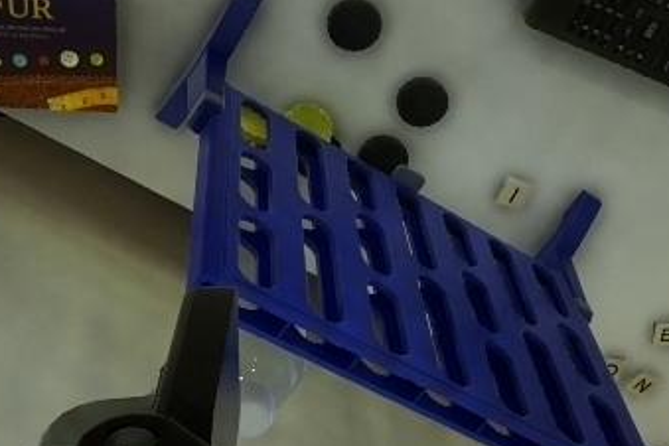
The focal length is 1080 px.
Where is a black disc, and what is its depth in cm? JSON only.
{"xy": [362, 18], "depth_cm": 64.1}
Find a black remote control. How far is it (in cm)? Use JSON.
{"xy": [622, 16], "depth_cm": 63.5}
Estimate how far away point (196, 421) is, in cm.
11.9
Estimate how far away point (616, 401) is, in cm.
57.8
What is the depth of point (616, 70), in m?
0.681
